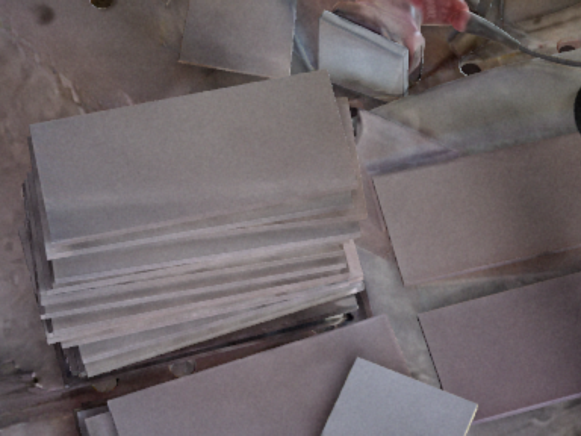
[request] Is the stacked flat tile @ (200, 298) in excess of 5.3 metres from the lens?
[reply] No.
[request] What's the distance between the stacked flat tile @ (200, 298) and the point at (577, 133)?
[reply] 0.46 metres.
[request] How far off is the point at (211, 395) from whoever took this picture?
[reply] 2.23 metres.
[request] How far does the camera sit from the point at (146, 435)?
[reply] 2.21 metres.
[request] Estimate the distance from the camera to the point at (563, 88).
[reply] 2.46 metres.
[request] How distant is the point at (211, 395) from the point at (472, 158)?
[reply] 0.38 metres.
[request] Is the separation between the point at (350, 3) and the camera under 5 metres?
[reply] Yes.
